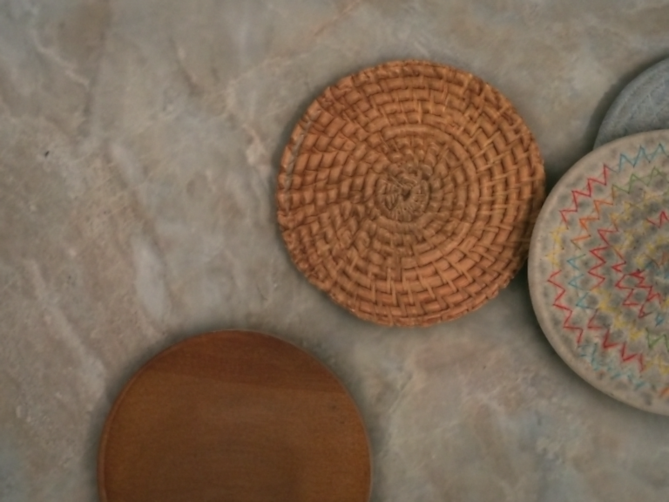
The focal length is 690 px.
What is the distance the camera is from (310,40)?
29.7 centimetres

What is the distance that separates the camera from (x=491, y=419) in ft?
0.90

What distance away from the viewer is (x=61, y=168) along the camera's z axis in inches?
11.95

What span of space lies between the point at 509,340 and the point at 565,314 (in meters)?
0.03

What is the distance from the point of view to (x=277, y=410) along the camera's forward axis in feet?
0.89

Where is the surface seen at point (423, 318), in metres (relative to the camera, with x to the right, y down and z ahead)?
(0.035, 0.027, 0.273)

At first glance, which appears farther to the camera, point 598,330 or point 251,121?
point 251,121

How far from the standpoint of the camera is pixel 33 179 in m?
0.30

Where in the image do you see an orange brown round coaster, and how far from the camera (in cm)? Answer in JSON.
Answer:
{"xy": [429, 228], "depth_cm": 27.7}

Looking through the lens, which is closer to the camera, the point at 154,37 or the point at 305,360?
the point at 305,360

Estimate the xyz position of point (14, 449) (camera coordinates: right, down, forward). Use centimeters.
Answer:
(-13.6, 8.4, 29.3)

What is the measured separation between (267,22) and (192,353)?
5.71 inches

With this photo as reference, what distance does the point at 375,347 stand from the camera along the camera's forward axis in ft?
0.92

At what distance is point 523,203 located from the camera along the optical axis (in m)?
0.27

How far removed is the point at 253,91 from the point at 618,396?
19.0cm

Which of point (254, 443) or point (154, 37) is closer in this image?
point (254, 443)

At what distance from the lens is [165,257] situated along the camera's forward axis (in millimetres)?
294

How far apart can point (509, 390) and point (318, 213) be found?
0.341 feet
